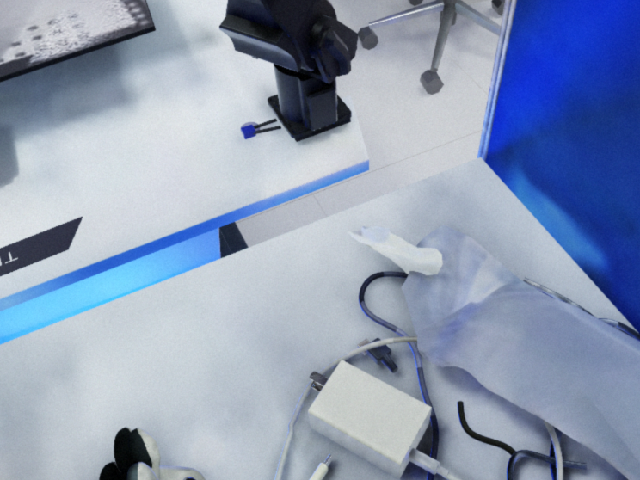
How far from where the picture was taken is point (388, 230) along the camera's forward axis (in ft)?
1.434

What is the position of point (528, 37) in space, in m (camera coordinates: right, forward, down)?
(0.151, 0.450, -0.147)

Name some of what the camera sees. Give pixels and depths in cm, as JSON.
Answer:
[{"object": "crumpled translucent sheet", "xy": [588, 362], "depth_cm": 36.9}, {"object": "white charging cable", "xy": [432, 467], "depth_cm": 38.1}, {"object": "white charger plug", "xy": [341, 415], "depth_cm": 39.6}, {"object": "black cables", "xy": [433, 425], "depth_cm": 41.4}]

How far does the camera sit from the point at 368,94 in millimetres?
1793

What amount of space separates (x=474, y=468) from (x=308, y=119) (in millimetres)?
340

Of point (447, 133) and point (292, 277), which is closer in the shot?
point (292, 277)

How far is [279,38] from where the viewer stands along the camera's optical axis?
480 mm

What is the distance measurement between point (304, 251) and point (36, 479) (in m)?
0.249

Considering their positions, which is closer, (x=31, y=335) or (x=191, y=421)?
(x=191, y=421)

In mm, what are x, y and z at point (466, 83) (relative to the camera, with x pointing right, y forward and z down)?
(424, 1797, -453)

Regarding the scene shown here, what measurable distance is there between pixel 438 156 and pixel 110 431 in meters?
1.314

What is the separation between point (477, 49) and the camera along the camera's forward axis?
189.3 centimetres

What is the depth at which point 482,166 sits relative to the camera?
1.854 ft

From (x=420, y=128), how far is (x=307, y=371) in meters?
1.331

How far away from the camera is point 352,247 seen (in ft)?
1.698

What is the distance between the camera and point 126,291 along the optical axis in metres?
0.800

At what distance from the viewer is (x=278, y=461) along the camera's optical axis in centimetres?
41.1

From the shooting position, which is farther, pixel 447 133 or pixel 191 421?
pixel 447 133
